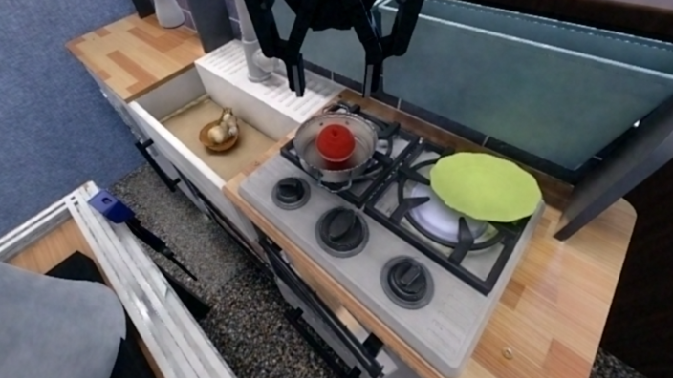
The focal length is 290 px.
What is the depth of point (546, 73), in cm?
25.5
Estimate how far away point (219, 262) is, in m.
0.872
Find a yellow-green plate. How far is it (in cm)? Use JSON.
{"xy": [501, 199], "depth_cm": 29.2}
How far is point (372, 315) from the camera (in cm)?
27.2
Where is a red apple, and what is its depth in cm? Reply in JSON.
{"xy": [335, 141], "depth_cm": 32.3}
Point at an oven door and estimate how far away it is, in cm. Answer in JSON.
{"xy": [336, 342], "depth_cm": 56.0}
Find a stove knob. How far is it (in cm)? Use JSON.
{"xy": [341, 225], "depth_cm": 29.8}
